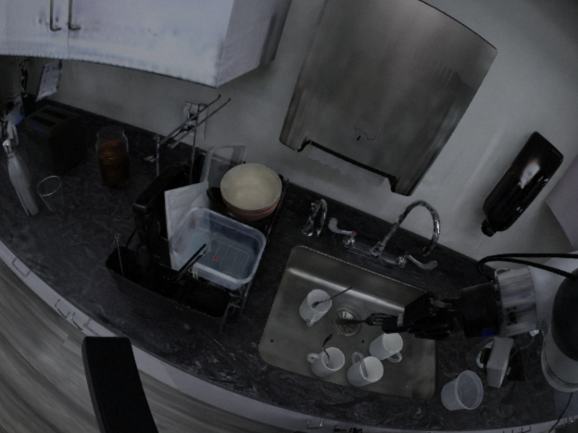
| the white mug at (373, 363) z-depth (centimeters) | 68.2 |
| the fork at (372, 319) range from camera (centimeters) | 40.5 |
| the fork at (372, 319) → the bowl at (264, 183) length (centimeters) | 45.5 |
